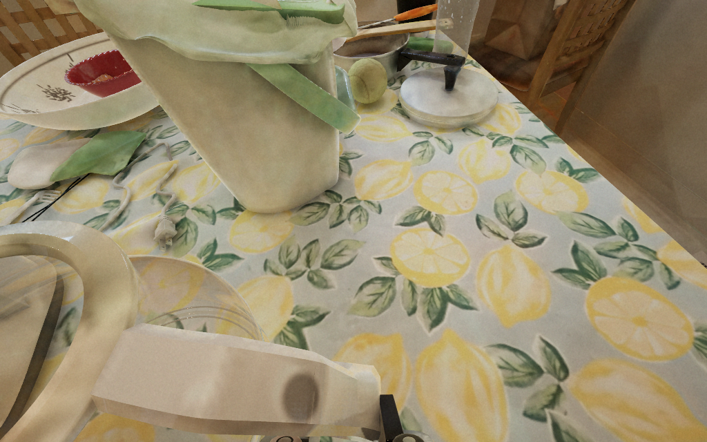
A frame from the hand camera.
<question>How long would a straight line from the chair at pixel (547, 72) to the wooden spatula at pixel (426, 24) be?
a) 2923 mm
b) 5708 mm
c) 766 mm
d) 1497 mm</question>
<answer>c</answer>
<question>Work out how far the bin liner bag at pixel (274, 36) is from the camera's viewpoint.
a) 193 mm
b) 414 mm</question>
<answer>a</answer>
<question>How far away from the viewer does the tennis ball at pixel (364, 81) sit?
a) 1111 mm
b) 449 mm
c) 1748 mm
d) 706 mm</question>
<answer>b</answer>
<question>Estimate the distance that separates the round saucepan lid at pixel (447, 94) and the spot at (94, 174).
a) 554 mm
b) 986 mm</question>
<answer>a</answer>
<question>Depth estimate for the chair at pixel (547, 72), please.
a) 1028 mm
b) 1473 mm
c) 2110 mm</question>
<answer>a</answer>
